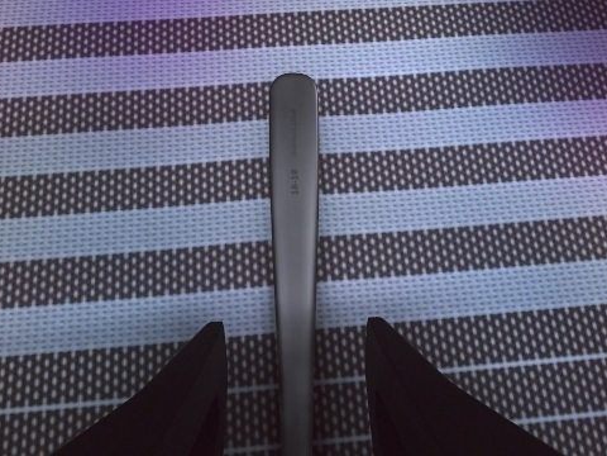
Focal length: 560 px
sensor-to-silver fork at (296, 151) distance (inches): 5.7
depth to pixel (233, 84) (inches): 6.0
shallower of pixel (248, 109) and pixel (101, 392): pixel (101, 392)
